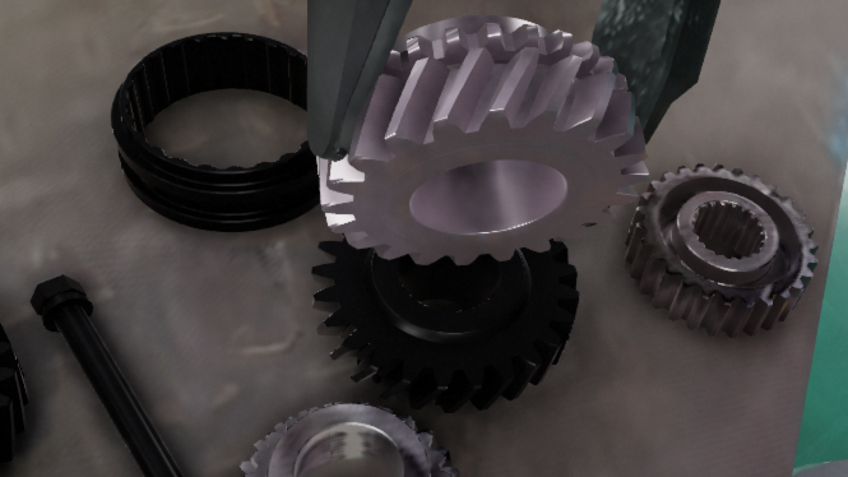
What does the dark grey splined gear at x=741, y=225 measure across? ~5.6 centimeters
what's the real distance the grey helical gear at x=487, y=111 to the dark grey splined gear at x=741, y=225 ~17.5 centimeters
